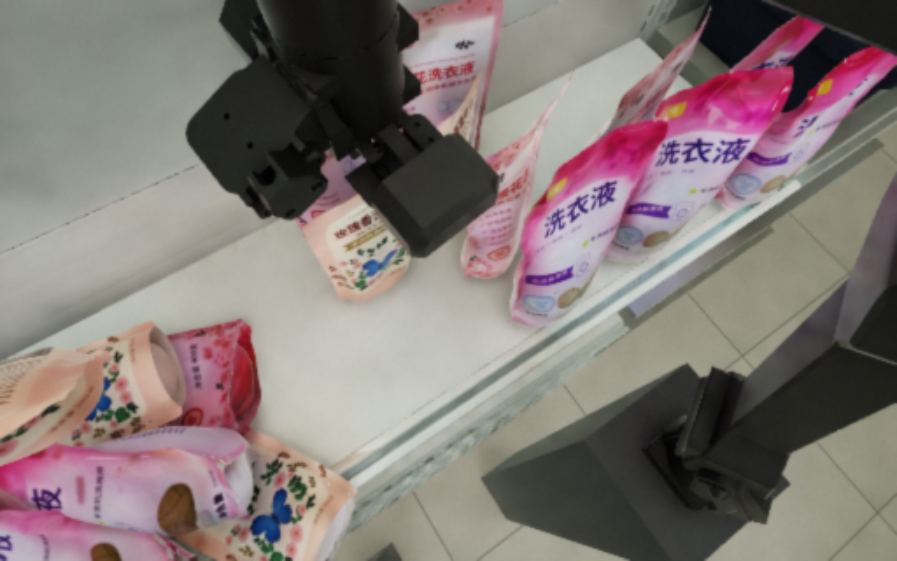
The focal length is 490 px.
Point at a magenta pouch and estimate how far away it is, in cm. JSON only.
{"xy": [155, 491], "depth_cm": 39.3}
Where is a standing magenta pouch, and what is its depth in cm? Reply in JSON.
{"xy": [598, 197], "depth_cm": 41.3}
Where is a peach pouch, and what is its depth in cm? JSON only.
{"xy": [41, 397], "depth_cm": 16.4}
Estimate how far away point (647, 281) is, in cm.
54.6
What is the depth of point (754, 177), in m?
0.523
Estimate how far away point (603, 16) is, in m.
0.607
